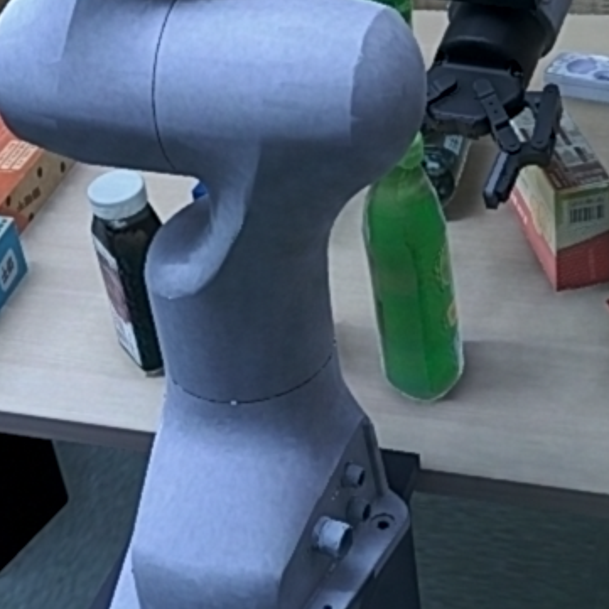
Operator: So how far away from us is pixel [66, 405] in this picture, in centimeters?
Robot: 112.4
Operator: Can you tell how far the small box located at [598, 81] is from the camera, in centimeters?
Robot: 137.4
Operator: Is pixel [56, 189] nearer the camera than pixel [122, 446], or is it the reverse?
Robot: pixel [122, 446]
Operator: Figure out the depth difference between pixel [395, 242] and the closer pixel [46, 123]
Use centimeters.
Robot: 20.0
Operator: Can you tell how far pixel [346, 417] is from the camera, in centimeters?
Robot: 92.3
